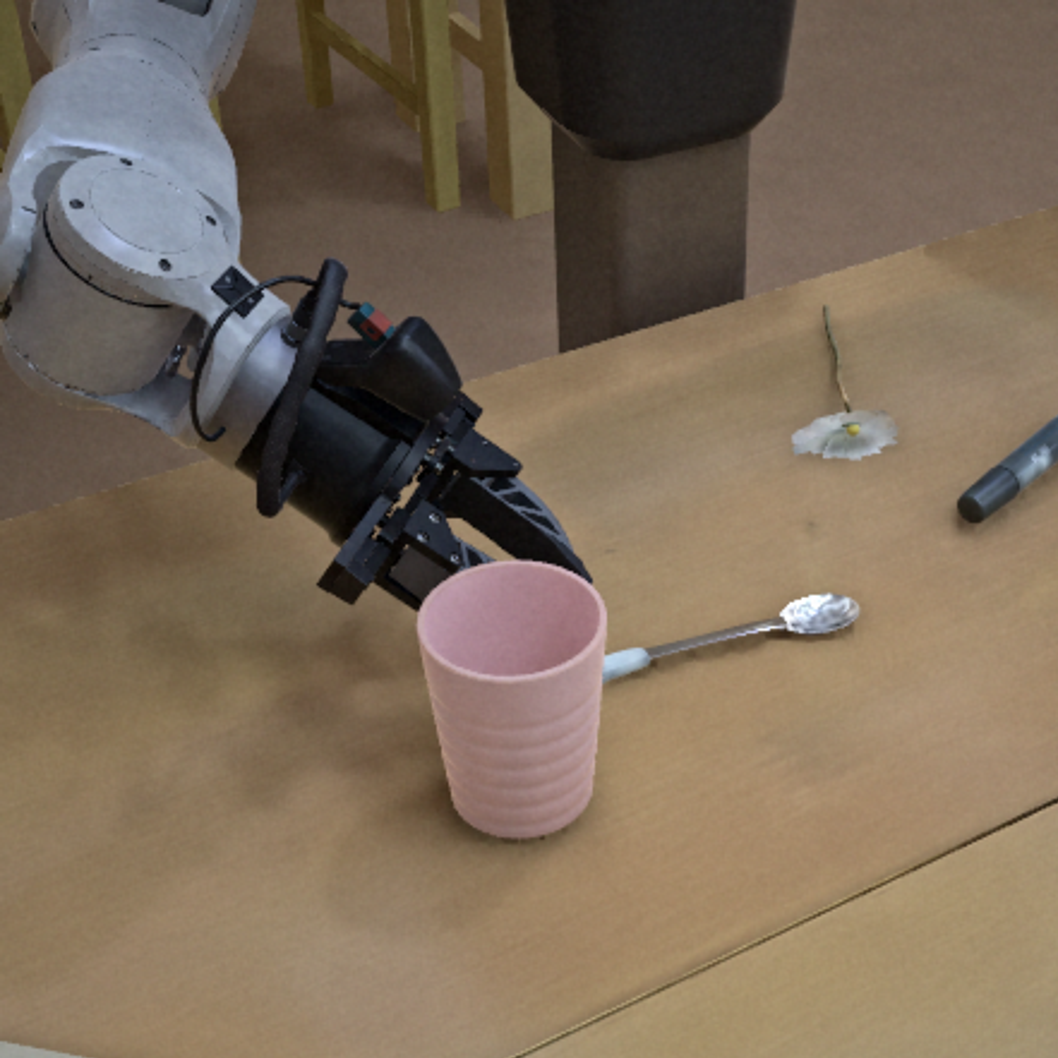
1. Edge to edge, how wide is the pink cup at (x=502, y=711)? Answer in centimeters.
7.1
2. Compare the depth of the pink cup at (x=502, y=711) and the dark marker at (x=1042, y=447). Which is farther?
dark marker
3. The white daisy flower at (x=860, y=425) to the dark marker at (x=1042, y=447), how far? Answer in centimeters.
10.3
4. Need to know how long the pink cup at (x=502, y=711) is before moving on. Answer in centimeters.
12.2
